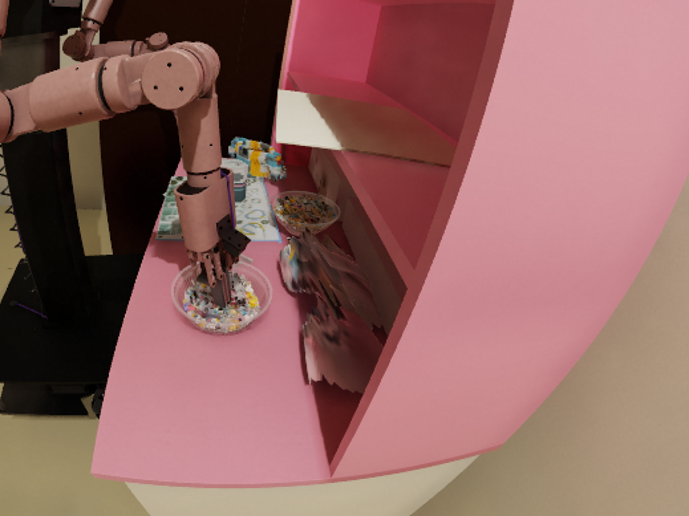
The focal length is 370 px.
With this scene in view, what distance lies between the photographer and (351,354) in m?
0.505

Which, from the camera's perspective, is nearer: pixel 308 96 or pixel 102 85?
pixel 102 85

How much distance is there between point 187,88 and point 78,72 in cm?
13.2

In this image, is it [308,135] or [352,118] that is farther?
[352,118]

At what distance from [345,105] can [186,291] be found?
1.395ft

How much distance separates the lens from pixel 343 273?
65.2 centimetres

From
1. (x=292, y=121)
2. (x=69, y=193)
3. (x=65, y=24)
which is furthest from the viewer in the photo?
(x=69, y=193)

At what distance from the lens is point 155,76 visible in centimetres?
26.7

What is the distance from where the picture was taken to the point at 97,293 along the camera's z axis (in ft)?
3.243

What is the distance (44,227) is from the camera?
2.276 feet

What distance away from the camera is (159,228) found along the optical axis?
2.348ft

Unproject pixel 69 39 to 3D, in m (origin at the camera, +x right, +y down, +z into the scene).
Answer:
(-0.770, -0.611, 0.711)

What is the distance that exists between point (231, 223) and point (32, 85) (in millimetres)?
309

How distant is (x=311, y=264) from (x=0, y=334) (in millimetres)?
980

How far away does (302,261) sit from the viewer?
2.096 ft

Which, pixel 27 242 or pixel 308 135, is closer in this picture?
pixel 308 135

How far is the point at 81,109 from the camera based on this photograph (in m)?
0.284

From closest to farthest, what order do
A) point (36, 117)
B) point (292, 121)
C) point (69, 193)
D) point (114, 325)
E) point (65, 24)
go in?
point (36, 117)
point (292, 121)
point (65, 24)
point (69, 193)
point (114, 325)

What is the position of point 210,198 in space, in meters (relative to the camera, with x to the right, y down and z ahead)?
(-0.158, -0.070, 0.415)

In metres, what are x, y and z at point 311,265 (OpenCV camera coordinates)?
(-0.057, 0.014, 0.635)

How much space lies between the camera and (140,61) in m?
0.290

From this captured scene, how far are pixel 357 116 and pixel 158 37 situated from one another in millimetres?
735

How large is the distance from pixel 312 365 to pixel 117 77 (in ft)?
1.357
